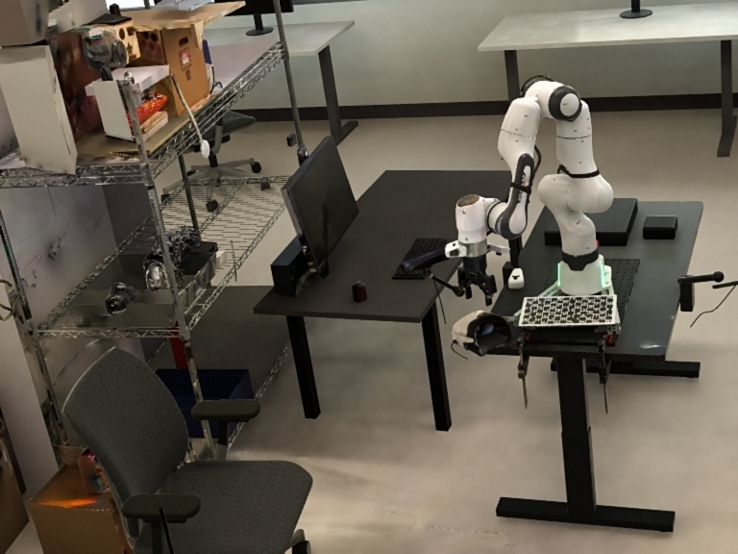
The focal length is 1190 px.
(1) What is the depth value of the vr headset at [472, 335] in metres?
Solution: 3.72 metres
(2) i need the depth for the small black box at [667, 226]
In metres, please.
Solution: 4.32 metres
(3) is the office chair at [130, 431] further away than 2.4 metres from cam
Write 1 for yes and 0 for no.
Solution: 1
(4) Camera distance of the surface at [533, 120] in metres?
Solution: 3.61 metres
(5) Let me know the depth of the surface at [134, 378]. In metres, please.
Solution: 3.75 metres
